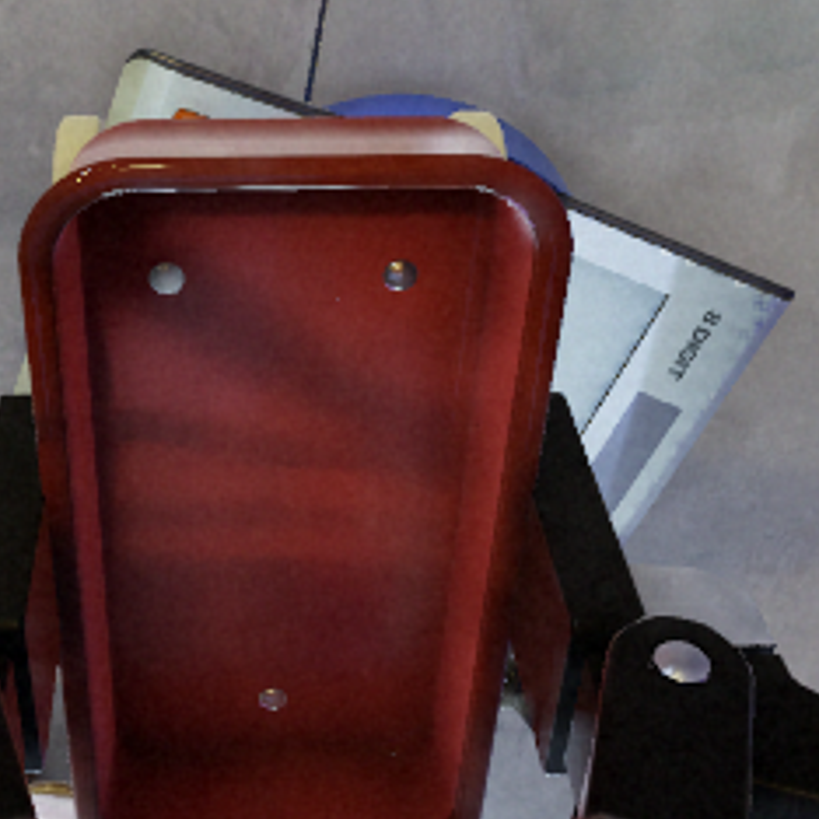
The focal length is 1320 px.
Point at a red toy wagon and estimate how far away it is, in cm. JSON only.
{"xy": [306, 425], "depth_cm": 14.9}
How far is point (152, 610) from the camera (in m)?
0.165
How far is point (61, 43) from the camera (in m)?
0.288
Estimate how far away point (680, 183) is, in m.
0.311
